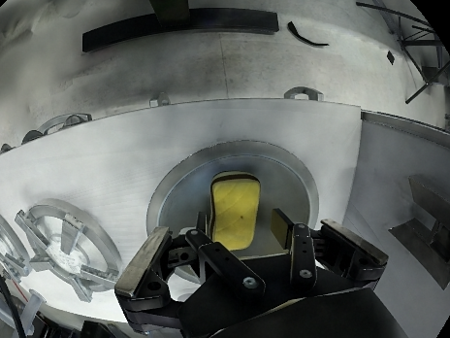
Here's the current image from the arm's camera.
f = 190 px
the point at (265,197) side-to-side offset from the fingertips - 4 cm to the right
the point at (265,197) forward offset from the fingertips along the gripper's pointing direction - 5 cm
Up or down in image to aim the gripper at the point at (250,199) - up
